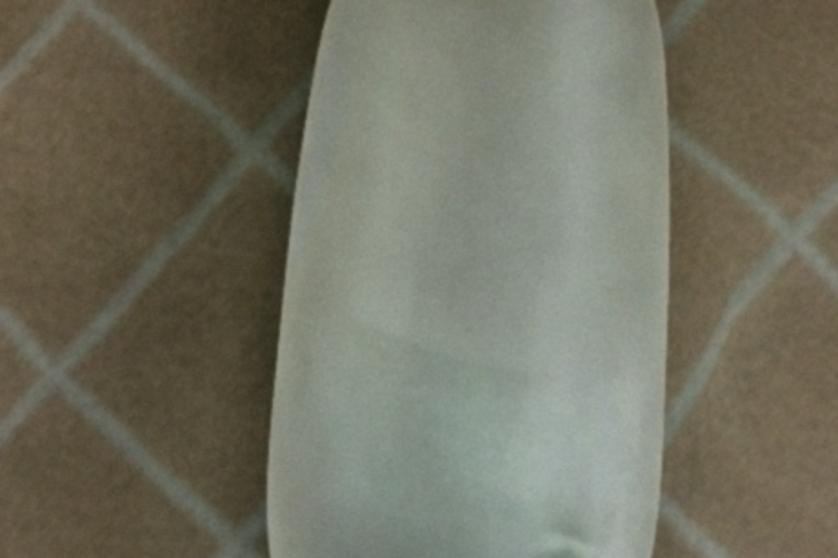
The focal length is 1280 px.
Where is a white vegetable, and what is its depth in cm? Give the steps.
Pixel: (513, 49)
Opposite edges: (278, 350), (665, 364)
Size in the image = sqrt((665 - 278)**2 + (364 - 350)**2) = 387 px
True size ~ 5.0 cm
Distance = focal length * true size / size in the image = 1280 * 5.0 / 387 = 16.5 cm
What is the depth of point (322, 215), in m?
0.163
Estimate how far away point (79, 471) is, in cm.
20.1
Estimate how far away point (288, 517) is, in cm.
15.8
